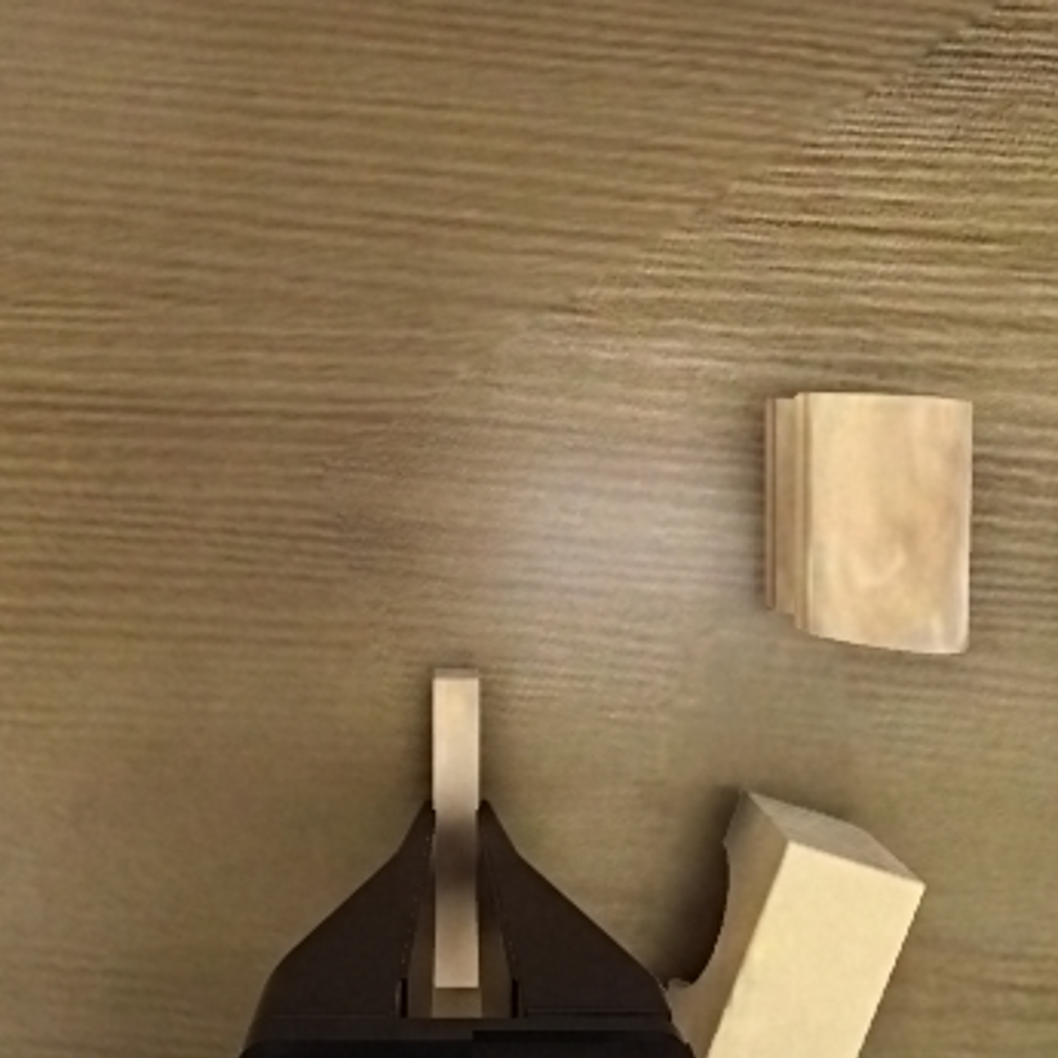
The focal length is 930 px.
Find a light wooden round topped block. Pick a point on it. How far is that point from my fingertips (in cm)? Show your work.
Where the fingertips would meet: pixel (458, 825), depth ≈ 20.7 cm
Light wooden round topped block: pixel (847, 541), depth ≈ 17.7 cm
Forward = object depth - fingertip depth = 17.7 - 20.7 = -3.0 cm
Right of the fingertips ≈ 7.4 cm
Down from the fingertips ≈ -6.3 cm
Distance = √(forward² + right² + down²) = √((-3.0)² + 7.4² + (-6.3)²) = 10.2 cm
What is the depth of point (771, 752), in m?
0.210
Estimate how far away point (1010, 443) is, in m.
0.202
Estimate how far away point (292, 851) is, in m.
0.212
